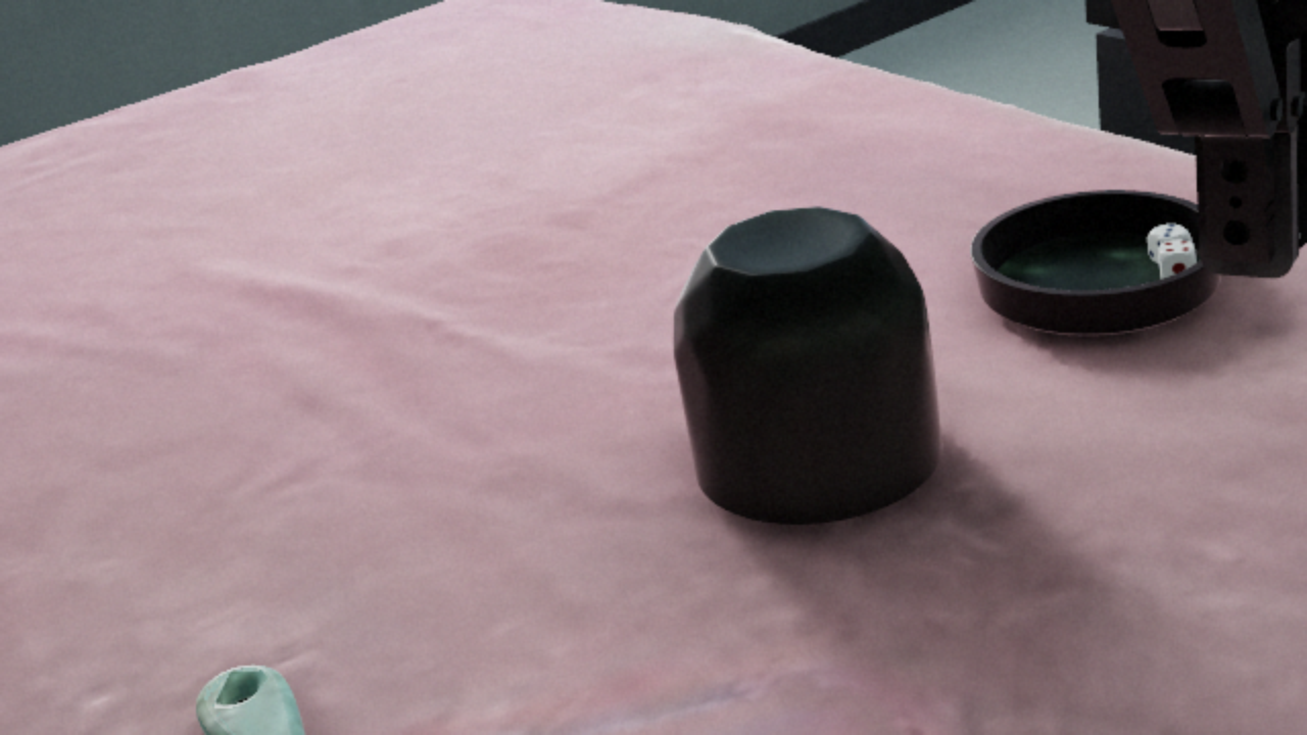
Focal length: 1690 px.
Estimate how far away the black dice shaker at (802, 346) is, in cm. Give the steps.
True size ≈ 9.0 cm
Edges: (785, 210), (824, 522)
Apparent size = √((824 - 785)² + (522 - 210)²) = 314 px
Distance from the camera = focal length · true size / apparent size = 1690 · 9.0 / 314 = 48.4 cm
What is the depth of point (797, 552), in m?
0.463
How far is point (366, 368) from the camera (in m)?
0.612
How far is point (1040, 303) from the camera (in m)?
0.540
